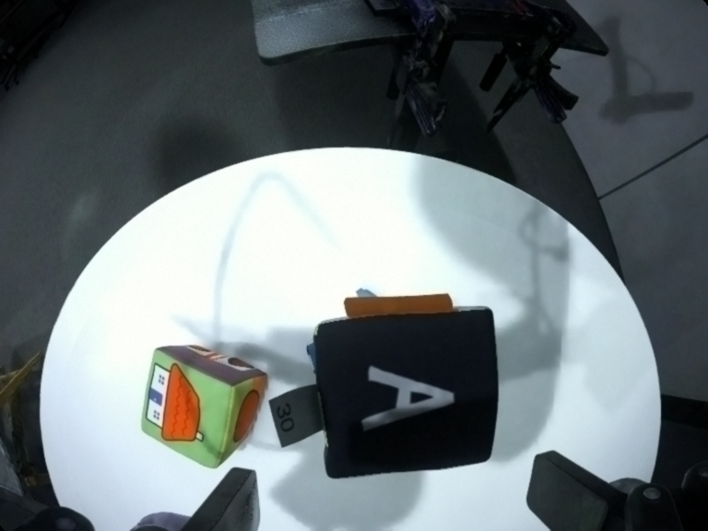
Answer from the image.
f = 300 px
Need depth of pixel (x=520, y=369) from the camera.
A) 146 mm B) 266 mm
B

What's the camera's distance to the block seen at (x=433, y=372)?
A) 188 mm B) 113 mm
B

Please identify which of pixel (x=62, y=340) and pixel (x=561, y=143) is nearest the camera.
A) pixel (x=62, y=340) B) pixel (x=561, y=143)
A

closer to camera: pixel (x=76, y=189) or pixel (x=396, y=288)?
A) pixel (x=396, y=288) B) pixel (x=76, y=189)
A

